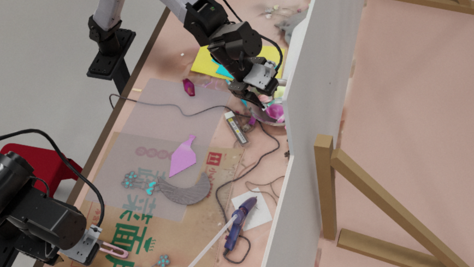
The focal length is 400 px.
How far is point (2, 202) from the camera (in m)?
0.538
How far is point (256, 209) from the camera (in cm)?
97.9
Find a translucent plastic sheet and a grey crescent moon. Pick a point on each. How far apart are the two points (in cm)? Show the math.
Translucent plastic sheet: at (158, 132), depth ≈ 110.6 cm
Grey crescent moon: at (181, 195), depth ≈ 99.5 cm
Difference across the image ≈ 18.7 cm
Depth difference = 110.6 - 99.5 = 11.1 cm
Straight-line distance = √(difference across the image² + depth difference²) = √(18.7² + 11.1²) = 21.7 cm
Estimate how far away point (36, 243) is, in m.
0.675
